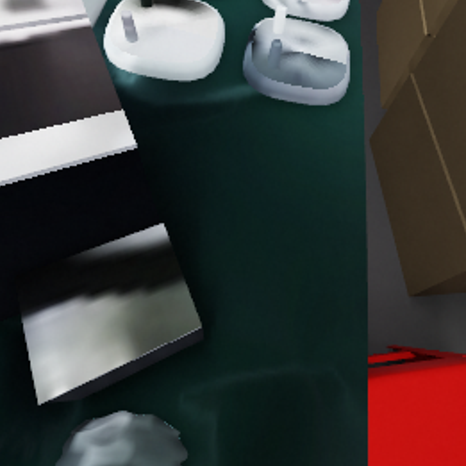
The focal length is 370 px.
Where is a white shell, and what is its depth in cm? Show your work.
Pixel: (165, 24)
Edges: (112, 13), (219, 60)
Size in the image = √((219 - 112)² + (60 - 13)²) = 117 px
True size ≈ 11.2 cm
Distance = focal length × true size / size in the image = 370 × 11.2 / 117 = 35.4 cm
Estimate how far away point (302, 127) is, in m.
0.351
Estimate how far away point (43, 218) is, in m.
0.162
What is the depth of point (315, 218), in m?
0.307
